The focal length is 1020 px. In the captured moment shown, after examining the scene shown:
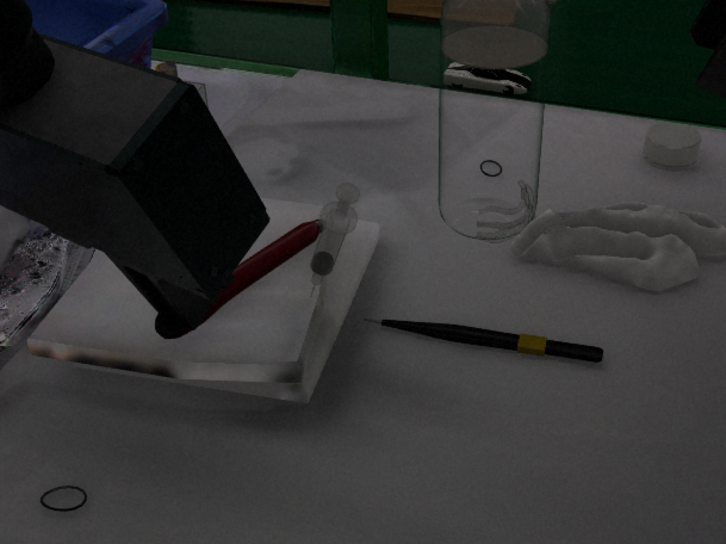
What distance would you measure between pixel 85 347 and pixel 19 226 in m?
0.144

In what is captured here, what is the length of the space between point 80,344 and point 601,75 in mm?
555

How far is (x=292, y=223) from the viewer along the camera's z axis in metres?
0.602

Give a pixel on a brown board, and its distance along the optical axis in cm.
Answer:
(296, 0), 104.0 cm

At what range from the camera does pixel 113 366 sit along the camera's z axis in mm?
522

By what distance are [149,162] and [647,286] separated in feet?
1.102

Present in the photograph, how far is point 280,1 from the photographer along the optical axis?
3.407ft

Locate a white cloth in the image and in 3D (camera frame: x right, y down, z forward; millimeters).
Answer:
[610, 252], at (148, -12, 604)

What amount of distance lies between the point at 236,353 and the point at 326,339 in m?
0.054

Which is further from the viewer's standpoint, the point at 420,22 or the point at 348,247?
the point at 420,22

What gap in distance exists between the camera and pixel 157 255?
1.300 ft

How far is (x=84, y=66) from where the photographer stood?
0.378 meters

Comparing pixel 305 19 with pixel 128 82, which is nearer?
pixel 128 82

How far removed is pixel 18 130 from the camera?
368mm

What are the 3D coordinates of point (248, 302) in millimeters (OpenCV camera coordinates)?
(-61, 16, 542)

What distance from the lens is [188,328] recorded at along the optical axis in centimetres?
51.0

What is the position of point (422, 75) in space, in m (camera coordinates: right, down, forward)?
(0.053, -0.175, 0.903)

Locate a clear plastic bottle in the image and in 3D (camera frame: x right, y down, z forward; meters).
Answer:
[475, 28], at (0.061, -0.133, 0.551)

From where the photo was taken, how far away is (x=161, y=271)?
0.412 metres
